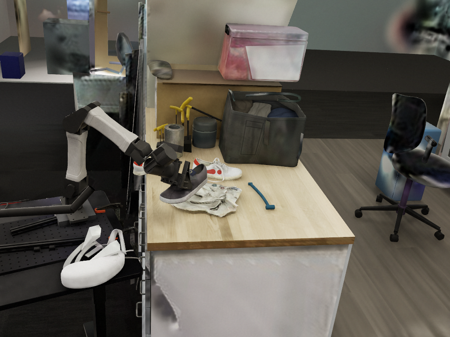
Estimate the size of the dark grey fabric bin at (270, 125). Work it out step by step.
Physical span ≈ 44.4 cm
Edges: (221, 125), (304, 130)
Span in pixels = sqrt((304 - 221)^2 + (130 - 125)^2) = 83 px
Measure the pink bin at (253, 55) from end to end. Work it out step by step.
Physical span ≈ 47.6 cm
Edges: (220, 55), (302, 64)
Span in pixels = sqrt((302 - 220)^2 + (64 - 55)^2) = 82 px
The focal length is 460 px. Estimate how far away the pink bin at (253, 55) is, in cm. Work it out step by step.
Depth = focal length * physical span / span in pixels = 460 * 47.6 / 82 = 267.0 cm
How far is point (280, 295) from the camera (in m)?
1.909
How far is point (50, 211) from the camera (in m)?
1.142
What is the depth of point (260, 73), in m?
2.559
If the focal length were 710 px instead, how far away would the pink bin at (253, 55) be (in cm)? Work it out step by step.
Depth = focal length * physical span / span in pixels = 710 * 47.6 / 82 = 412.1 cm
